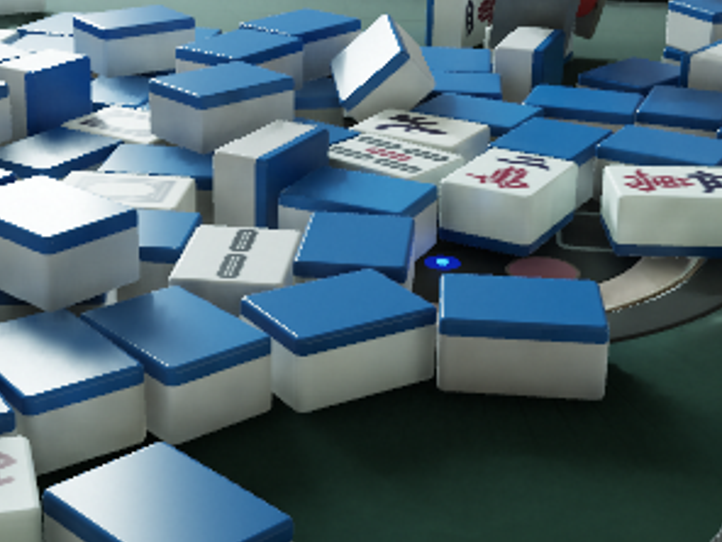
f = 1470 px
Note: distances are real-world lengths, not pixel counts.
[INFO] Euclidean pixel (x=52, y=328)–pixel (x=318, y=506): 9.0 centimeters
[INFO] pixel (x=193, y=150) camera distance: 53.3 centimeters
[INFO] greater camera distance (pixel (x=584, y=235), pixel (x=676, y=369)): pixel (x=584, y=235)
[INFO] estimated depth of pixel (x=503, y=30): 70.0 centimeters
